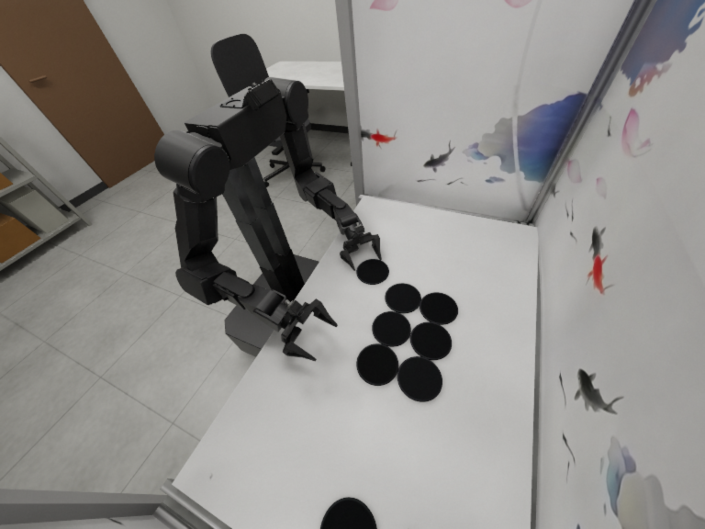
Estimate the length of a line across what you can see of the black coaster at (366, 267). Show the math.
True span ≈ 11.2 cm
Edge pixels: (356, 271), (388, 271)
Apparent span = 388 - 356 = 32 px
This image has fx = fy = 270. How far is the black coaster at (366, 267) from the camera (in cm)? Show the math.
Depth = focal length × true span / apparent span = 270 × 11.2 / 32 = 94.5 cm
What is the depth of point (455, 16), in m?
0.76
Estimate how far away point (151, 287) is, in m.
2.00
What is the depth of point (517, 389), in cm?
66.7
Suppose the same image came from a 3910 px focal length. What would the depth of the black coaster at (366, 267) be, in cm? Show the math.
Depth = focal length × true span / apparent span = 3910 × 11.2 / 32 = 1368.5 cm
